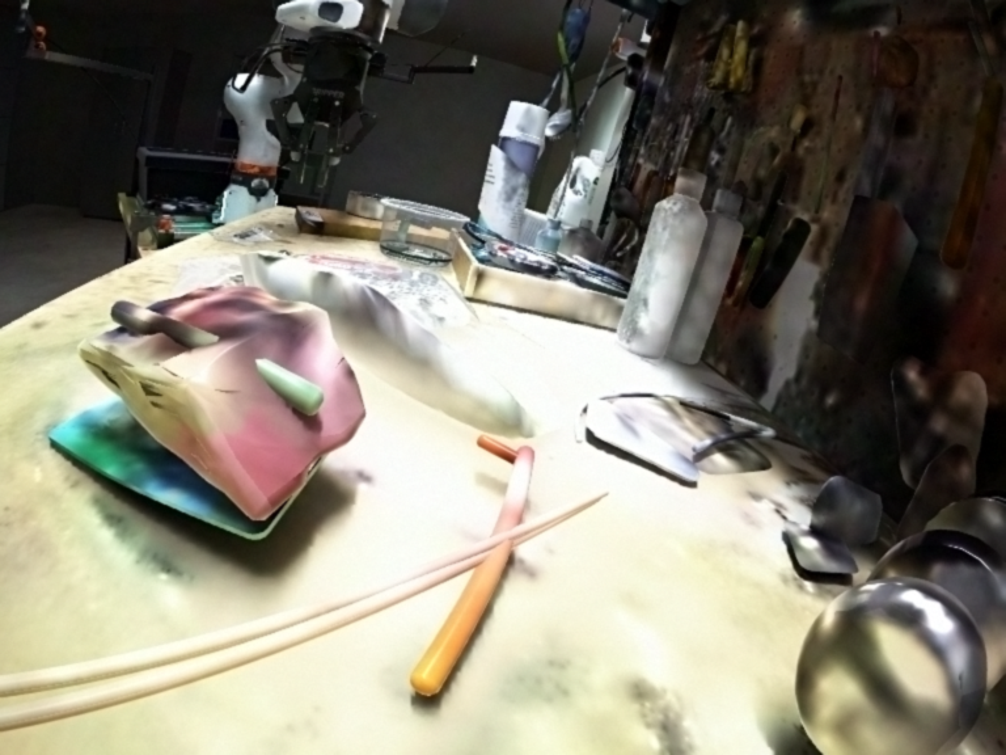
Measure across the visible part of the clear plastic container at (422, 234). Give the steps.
Physical size ~ 9.7 cm
Edge pixels: (381, 226), (457, 242)
Size in the image = sqrt((457 - 381)**2 + (242 - 226)**2) = 78 px
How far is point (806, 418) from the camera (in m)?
0.380
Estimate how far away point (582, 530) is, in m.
0.190
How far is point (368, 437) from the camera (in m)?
0.212
